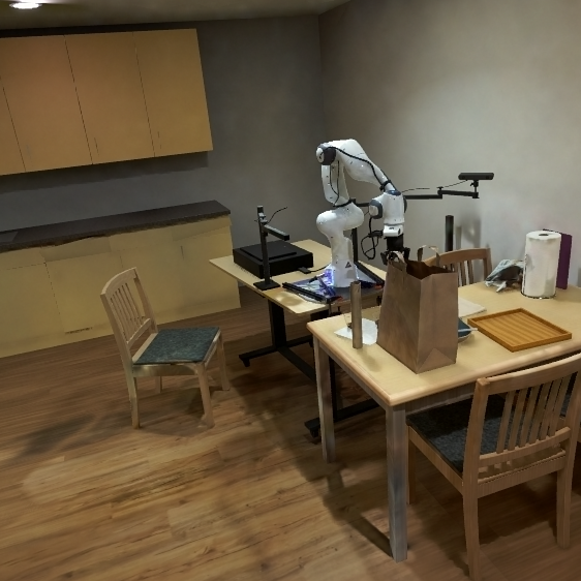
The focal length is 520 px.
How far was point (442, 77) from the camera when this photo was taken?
3.319 metres

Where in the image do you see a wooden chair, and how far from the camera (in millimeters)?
(465, 432), 2064 millimeters

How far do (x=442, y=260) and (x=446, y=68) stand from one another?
1.285m

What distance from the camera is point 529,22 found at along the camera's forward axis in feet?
8.536

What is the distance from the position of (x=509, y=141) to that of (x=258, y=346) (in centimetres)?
222.0

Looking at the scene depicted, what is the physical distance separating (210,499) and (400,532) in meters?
0.945

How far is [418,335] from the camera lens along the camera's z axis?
6.058 ft

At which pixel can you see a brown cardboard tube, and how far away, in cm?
[354, 305], 206.3 cm

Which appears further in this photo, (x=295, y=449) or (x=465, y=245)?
(x=465, y=245)

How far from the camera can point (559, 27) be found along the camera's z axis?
2444 millimetres

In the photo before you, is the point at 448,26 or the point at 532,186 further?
the point at 448,26

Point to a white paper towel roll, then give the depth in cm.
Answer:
[547,242], 234.7 cm

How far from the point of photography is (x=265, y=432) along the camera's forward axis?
9.682 feet

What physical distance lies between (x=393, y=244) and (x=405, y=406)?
0.737m

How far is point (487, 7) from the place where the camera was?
9.358 ft

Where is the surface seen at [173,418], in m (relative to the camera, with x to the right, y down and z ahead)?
(-0.715, 0.780, 3.181)

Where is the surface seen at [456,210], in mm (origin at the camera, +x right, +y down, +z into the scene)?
(1093, -526, 3445)

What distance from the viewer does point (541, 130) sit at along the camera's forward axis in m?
2.658

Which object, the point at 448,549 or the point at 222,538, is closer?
the point at 448,549

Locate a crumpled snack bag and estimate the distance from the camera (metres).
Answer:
(513, 274), 2.730 metres

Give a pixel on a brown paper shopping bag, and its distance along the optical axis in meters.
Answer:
(425,334), 1.868 meters

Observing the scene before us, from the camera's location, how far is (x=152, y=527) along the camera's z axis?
2347 millimetres
